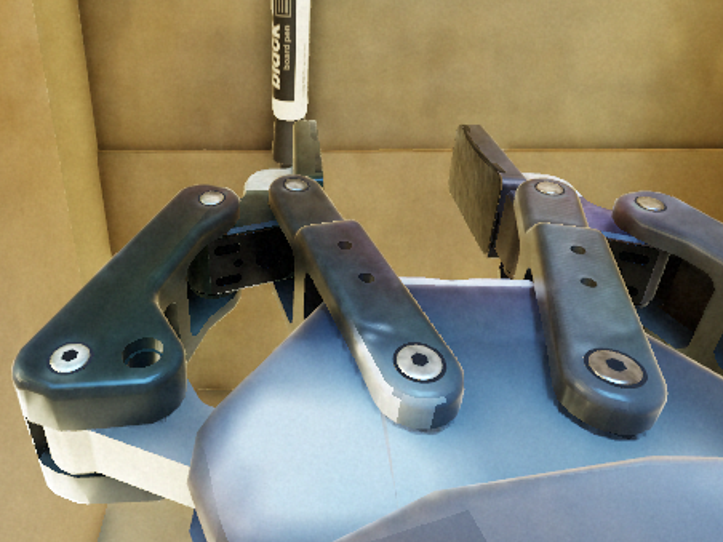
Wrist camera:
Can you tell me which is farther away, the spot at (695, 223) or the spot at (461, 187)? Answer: spot at (461, 187)
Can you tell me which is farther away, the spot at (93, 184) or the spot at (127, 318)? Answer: spot at (93, 184)
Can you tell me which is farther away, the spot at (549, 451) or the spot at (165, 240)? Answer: spot at (165, 240)
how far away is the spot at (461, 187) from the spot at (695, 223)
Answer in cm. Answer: 5.6
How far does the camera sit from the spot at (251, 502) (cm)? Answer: 6.8
